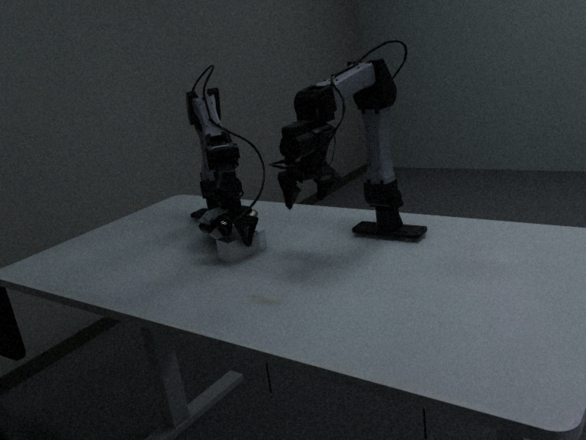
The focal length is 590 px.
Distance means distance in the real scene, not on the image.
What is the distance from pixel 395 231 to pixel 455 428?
0.825 meters

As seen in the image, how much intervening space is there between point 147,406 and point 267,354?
140.7 cm

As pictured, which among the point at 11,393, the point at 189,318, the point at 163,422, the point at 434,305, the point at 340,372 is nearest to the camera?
the point at 340,372

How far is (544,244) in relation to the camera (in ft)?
4.662

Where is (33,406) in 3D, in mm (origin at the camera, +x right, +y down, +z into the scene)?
(-1080, 776, 2442)

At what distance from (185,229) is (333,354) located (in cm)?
95.3

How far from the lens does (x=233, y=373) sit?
2.416 metres

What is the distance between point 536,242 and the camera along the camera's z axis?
144.0cm

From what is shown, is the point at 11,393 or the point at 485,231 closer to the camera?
the point at 485,231

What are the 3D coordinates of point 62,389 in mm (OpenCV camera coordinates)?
(-996, 732, 2534)

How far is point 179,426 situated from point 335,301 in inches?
45.03

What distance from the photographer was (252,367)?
98.46 inches

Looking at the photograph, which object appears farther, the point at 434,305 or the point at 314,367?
the point at 434,305

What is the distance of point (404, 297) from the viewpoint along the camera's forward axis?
1263 mm

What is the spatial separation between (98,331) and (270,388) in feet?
3.811

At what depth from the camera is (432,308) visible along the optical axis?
3.936 feet

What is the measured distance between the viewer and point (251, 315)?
1.279 meters

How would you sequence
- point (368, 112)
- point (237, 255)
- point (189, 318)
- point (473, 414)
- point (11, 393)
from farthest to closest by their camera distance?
point (11, 393), point (237, 255), point (368, 112), point (189, 318), point (473, 414)

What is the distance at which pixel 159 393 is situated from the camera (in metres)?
2.102

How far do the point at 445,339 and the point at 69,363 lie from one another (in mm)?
2172

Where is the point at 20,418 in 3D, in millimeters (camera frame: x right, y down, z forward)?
(-1098, 802, 2371)

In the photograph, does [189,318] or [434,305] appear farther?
[189,318]

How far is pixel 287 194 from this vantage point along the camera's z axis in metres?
1.380
